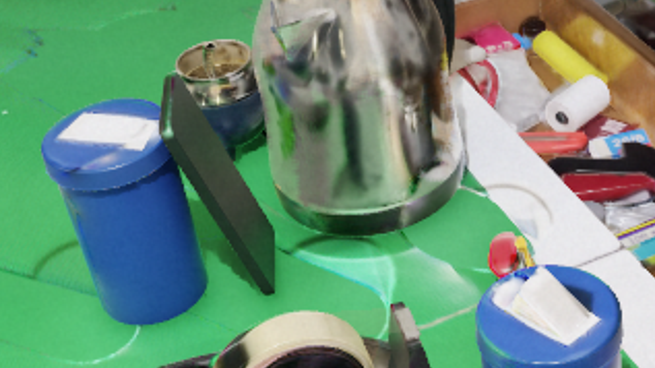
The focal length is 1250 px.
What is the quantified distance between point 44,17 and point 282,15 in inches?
20.44

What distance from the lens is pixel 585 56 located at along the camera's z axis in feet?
4.246

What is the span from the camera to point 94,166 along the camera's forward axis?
33.47 inches

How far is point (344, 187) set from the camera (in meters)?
0.952

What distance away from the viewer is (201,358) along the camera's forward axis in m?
0.778

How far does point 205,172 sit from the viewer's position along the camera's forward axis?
0.884 m

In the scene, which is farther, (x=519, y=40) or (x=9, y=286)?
(x=519, y=40)

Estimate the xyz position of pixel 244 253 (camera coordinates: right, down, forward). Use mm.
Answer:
(-59, 50, 909)

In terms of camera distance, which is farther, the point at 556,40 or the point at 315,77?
the point at 556,40

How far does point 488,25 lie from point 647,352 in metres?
0.596

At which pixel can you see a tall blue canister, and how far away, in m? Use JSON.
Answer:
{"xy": [151, 286], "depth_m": 0.912}

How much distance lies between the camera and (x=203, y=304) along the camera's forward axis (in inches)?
37.20

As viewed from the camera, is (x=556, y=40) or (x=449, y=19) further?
(x=556, y=40)

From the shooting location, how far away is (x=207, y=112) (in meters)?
1.048

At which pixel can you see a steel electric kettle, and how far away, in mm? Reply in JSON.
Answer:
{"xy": [370, 145], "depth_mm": 931}

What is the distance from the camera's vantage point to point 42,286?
39.05 inches

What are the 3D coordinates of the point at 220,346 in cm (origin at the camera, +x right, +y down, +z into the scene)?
(-7.6, 11.6, 90.6)

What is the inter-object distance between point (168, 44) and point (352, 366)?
588 mm

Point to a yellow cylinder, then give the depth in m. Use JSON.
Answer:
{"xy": [546, 50], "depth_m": 1.330}

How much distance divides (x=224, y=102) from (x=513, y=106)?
34.9 cm
